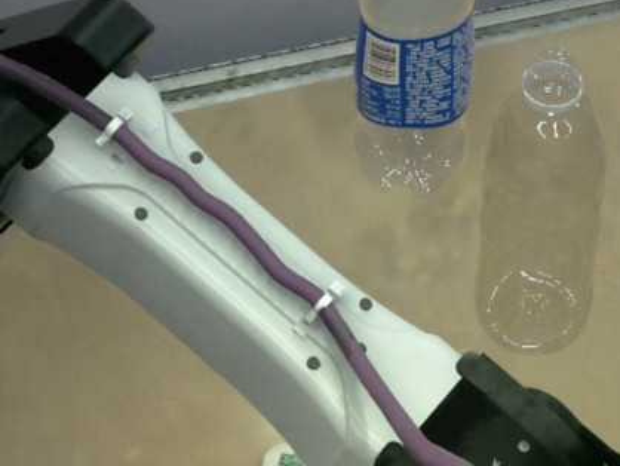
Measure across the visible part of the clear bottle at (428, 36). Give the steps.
Actual size ≈ 6.3 cm
Opposite edges: (357, 35), (474, 38)
Apparent size = √((474 − 357)² + (38 − 35)²) = 117 px
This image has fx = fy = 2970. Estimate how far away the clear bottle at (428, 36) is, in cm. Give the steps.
Distance = focal length × actual size / apparent size = 2970 × 6.3 / 117 = 159.9 cm
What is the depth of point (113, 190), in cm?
111.2
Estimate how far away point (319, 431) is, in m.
1.116
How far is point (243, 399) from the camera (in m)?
1.584
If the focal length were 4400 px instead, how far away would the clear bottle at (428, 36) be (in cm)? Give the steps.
Distance = focal length × actual size / apparent size = 4400 × 6.3 / 117 = 236.9 cm
